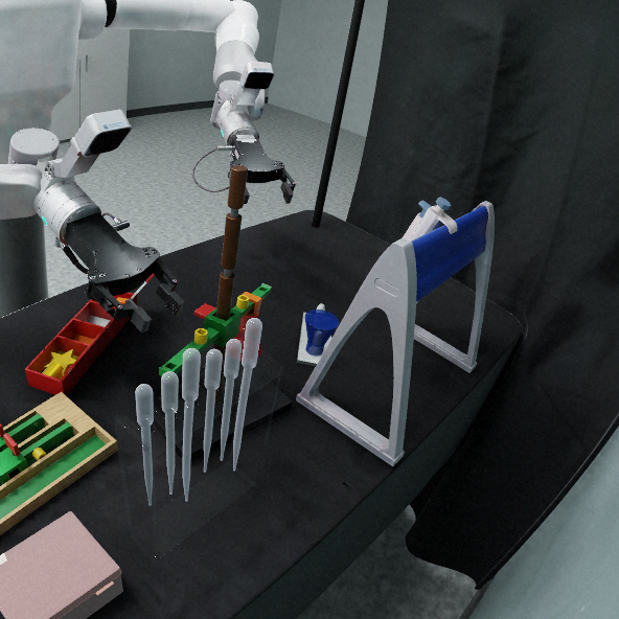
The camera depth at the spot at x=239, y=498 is 543 mm.
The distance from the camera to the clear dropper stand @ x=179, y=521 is 488 mm.
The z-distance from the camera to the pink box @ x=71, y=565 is 378 mm.
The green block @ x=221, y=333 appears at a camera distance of 560 mm.
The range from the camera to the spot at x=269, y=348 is 778 mm.
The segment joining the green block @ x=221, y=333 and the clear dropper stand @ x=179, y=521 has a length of 212 mm.
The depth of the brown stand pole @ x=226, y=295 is 547 mm.
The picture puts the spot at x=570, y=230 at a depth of 877 mm.
